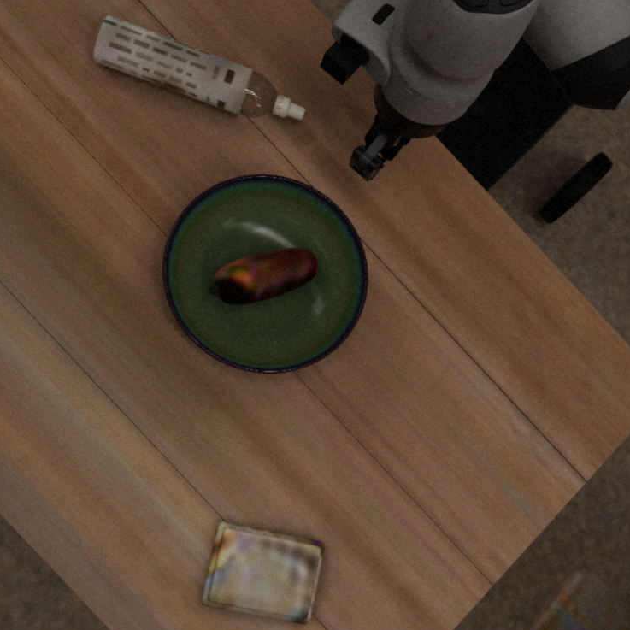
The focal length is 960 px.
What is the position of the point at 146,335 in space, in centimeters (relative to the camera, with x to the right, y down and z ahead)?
(-16.8, 2.1, 97.6)

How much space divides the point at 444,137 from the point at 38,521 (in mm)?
901

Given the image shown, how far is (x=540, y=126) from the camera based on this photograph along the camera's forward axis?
4.310ft

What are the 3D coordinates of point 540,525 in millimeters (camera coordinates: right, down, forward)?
(239, 223, 1000)

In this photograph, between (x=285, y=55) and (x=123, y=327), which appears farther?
(x=285, y=55)

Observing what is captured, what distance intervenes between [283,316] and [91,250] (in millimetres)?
204

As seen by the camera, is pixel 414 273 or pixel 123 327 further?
pixel 414 273

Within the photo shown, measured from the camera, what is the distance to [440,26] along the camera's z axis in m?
0.678

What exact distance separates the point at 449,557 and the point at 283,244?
364 millimetres

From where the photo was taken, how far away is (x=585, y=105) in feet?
2.449

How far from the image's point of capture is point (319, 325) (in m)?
0.965

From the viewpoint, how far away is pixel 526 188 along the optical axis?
5.226ft

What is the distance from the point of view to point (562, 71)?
2.404 ft

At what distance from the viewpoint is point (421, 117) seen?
2.616 ft

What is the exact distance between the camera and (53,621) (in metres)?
1.322

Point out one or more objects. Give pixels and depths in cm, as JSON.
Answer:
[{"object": "cream rectangular slab", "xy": [254, 563], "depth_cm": 92.4}, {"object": "white patterned container", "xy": [126, 55], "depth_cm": 99.4}]

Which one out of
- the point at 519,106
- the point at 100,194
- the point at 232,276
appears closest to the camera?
the point at 232,276

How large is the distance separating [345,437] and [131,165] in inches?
14.08
